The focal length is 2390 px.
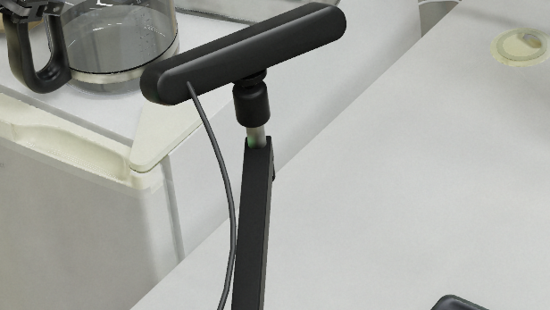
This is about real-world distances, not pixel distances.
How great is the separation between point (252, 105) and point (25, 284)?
3.336 feet

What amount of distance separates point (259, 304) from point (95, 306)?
101.4 centimetres

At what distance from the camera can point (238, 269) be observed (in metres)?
1.825

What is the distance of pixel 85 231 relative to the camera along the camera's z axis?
270.7 cm

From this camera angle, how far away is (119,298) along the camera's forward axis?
9.016 feet

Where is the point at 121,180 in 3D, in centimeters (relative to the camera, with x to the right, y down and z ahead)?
(-16.8, 2.8, 262.2)

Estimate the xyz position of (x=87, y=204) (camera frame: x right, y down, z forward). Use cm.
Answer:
(-21.0, 5.5, 267.3)

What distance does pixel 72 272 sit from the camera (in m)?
2.773

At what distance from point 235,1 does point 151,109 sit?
18.6 cm

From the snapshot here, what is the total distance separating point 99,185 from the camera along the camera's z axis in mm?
2638

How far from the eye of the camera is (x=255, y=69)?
1.864m

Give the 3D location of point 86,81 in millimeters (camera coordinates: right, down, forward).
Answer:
(-211, -82, 2675)

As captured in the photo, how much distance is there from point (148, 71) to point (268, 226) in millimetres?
157

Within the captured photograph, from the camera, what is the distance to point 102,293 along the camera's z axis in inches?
108.73

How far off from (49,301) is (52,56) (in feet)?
1.074

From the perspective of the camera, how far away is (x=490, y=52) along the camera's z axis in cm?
290.3

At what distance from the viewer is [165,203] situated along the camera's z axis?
2.642 m
